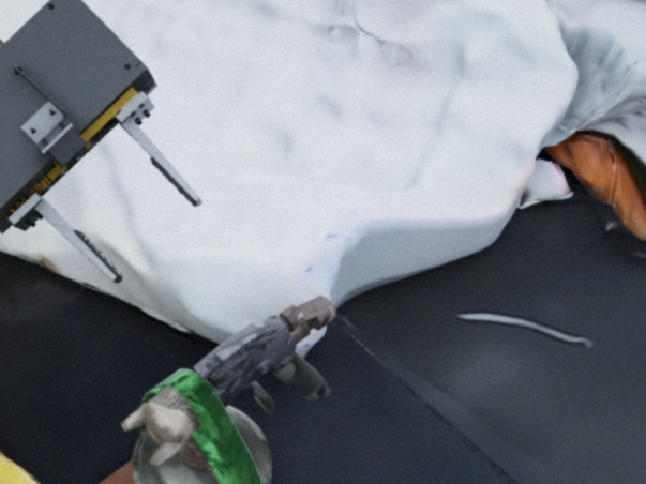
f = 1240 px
pixel <536, 260> distance from viewpoint: 113.3 cm
viewer distance to pixel <21, 274>: 110.9 cm
pixel <241, 274> camera range: 97.6 cm
